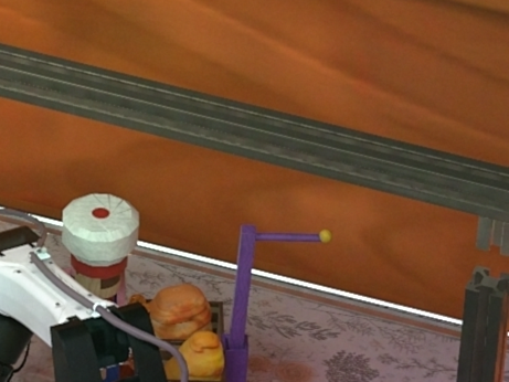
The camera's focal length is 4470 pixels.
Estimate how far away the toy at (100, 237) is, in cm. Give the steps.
Actual size ≈ 8.4 cm
Edge pixels: (100, 194), (100, 279)
Size in the image = 279 − 194 = 85 px
Depth = focal length × actual size / size in the image = 4470 × 8.4 / 85 = 441.7 cm
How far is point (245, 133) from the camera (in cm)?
338.6
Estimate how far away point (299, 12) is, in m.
4.646
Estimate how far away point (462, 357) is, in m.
3.363
